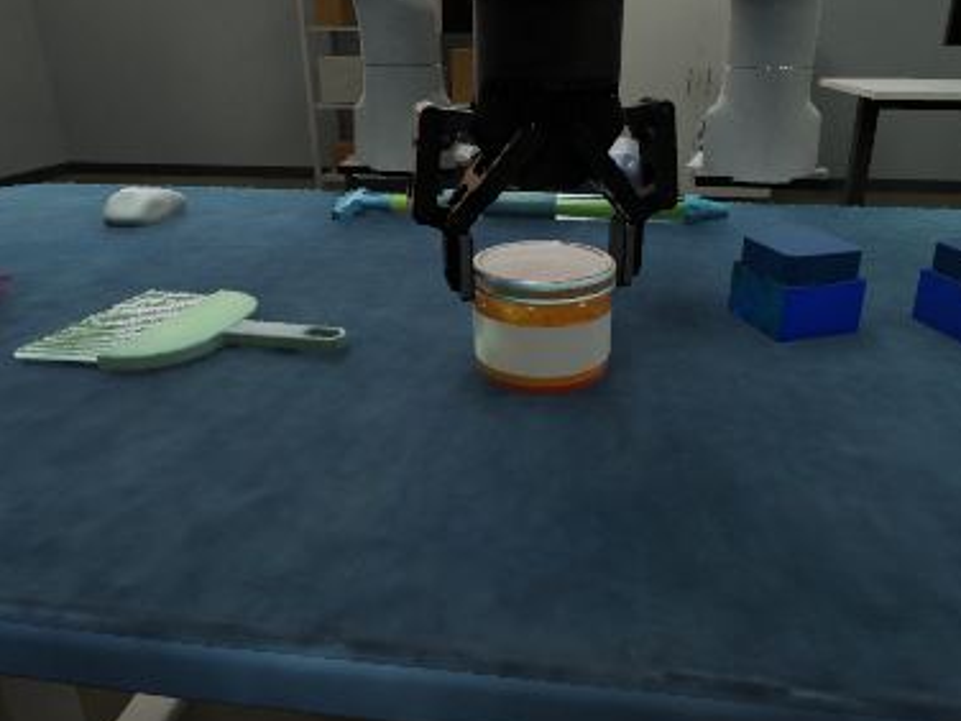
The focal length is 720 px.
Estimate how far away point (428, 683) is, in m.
0.230
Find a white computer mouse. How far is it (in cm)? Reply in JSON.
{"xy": [162, 205], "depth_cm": 75.9}
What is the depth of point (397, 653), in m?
0.234
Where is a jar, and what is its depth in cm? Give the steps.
Location: (527, 351)
Edges: (475, 345), (610, 343)
Size in the image = √((610 − 475)² + (345 − 343)²) = 135 px
Physical size ≈ 7.6 cm
Distance from the camera = focal length × physical size / size in the image = 720 × 7.6 / 135 = 40.5 cm
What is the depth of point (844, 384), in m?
0.411
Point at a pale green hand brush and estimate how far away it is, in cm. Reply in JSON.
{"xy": [141, 328], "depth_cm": 47.2}
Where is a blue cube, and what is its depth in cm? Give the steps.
Location: (814, 297)
Edges: (731, 285), (865, 285)
Size in the image = 865 − 731 = 134 px
Physical size ≈ 8.6 cm
Distance from the camera = focal length × physical size / size in the image = 720 × 8.6 / 134 = 46.2 cm
